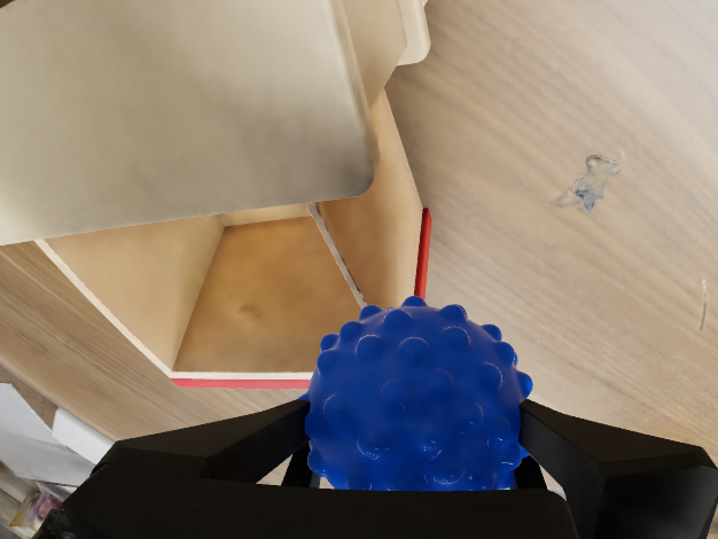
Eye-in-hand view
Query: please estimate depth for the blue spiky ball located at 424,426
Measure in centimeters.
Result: It's roughly 11.4 centimeters from the lens.
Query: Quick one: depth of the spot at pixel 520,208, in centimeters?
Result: Roughly 25.4 centimeters.
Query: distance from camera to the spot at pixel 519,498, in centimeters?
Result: It's about 6.7 centimeters away.
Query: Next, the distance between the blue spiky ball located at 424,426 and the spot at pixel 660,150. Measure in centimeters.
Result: Approximately 17.9 centimeters.
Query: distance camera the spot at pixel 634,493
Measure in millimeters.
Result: Depth: 69 millimeters.
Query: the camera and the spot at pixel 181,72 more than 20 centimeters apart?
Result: no
